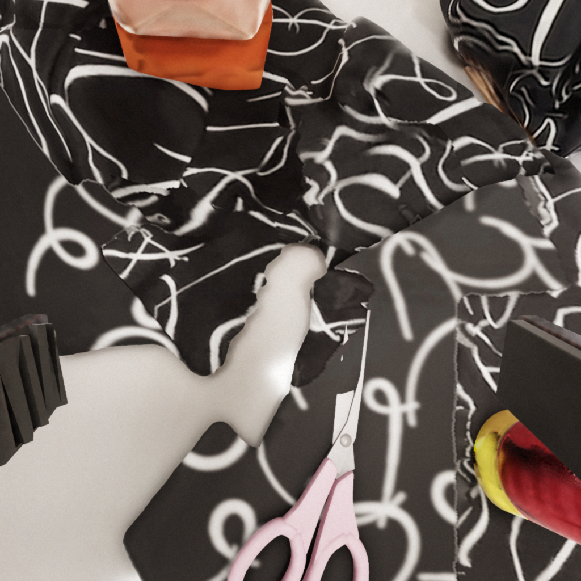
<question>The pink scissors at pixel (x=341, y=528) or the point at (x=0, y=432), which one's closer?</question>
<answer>point at (x=0, y=432)</answer>
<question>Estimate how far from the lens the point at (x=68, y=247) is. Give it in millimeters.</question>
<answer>191</answer>
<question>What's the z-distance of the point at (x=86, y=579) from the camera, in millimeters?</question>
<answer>182</answer>
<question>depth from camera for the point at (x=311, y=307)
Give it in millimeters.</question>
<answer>225</answer>
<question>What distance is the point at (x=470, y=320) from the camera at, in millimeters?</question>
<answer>245</answer>
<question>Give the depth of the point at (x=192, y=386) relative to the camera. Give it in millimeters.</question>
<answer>209</answer>
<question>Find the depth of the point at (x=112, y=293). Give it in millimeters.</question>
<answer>196</answer>
